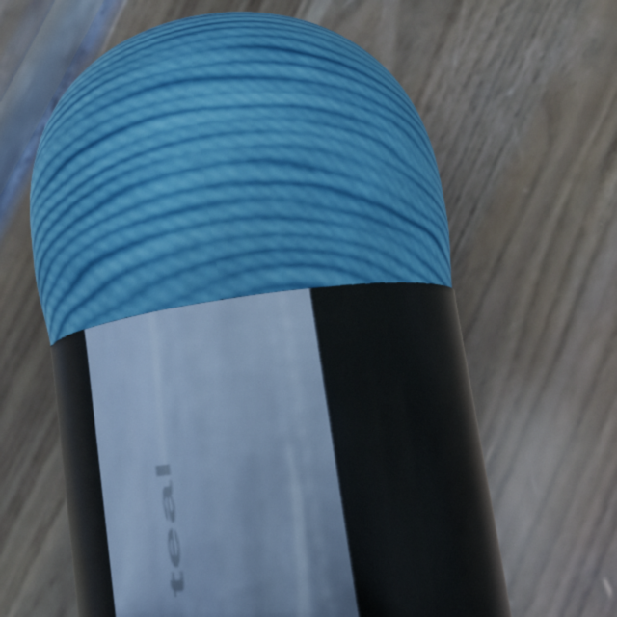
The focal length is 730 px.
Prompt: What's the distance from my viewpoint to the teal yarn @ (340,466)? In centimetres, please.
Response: 14.2

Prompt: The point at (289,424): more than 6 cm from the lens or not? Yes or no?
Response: Yes.

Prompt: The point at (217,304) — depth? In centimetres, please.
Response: 14.4

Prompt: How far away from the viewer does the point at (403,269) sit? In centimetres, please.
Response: 15.8

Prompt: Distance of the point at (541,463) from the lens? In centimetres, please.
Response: 23.2

